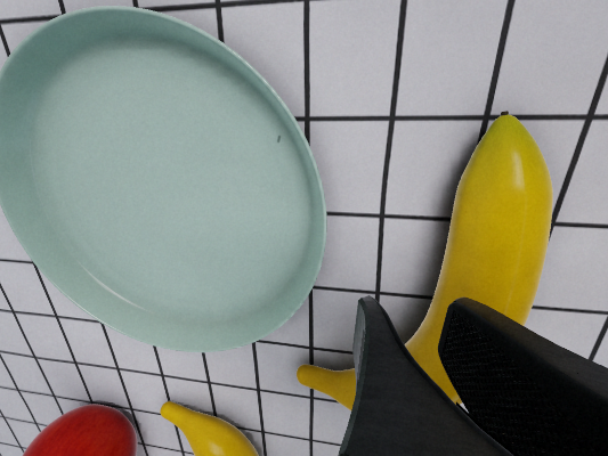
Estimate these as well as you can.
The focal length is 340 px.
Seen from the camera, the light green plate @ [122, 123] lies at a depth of 175 mm.
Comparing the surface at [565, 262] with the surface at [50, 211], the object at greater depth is the surface at [50, 211].
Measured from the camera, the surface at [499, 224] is 134 mm away.
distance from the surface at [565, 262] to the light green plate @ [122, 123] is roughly 236 mm
